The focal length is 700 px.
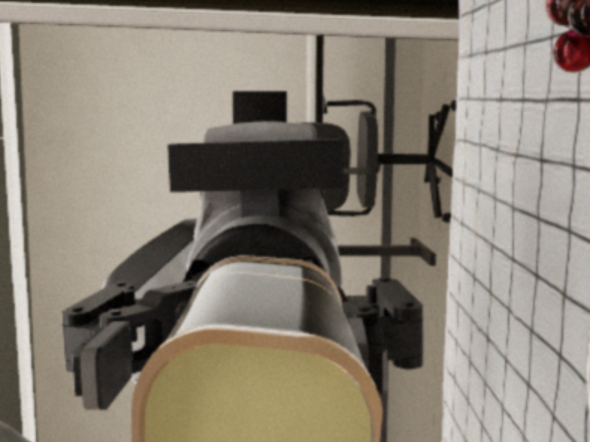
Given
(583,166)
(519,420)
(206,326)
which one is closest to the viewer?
(206,326)

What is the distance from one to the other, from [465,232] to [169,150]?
1.177ft

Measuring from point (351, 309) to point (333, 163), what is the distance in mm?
106

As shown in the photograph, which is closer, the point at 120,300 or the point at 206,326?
the point at 206,326

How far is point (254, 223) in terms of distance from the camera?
347 mm

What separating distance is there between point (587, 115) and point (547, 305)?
0.410ft

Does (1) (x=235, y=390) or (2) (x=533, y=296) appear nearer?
(1) (x=235, y=390)

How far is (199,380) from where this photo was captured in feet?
0.44

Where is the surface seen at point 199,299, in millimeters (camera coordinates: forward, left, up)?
(168, 23, -19)

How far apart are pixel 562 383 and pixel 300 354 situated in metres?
0.33

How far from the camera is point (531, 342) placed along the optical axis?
470 mm

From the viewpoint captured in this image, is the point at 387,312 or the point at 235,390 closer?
the point at 235,390

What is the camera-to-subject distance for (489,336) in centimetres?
56.5

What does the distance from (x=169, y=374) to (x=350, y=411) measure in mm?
36

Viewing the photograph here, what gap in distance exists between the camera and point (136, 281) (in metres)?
0.46

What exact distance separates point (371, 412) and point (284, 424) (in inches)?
0.67

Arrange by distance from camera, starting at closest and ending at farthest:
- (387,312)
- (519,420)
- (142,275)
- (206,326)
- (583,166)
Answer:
(206,326)
(387,312)
(583,166)
(142,275)
(519,420)

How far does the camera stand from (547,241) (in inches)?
17.46

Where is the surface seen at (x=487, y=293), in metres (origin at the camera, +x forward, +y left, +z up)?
(0.570, -0.156, -0.059)

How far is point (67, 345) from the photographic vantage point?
0.28m

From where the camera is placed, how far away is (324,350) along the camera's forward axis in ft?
0.43

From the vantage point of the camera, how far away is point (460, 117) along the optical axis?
0.66 metres

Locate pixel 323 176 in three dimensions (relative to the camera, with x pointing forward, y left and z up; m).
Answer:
(0.359, -0.014, 0.023)
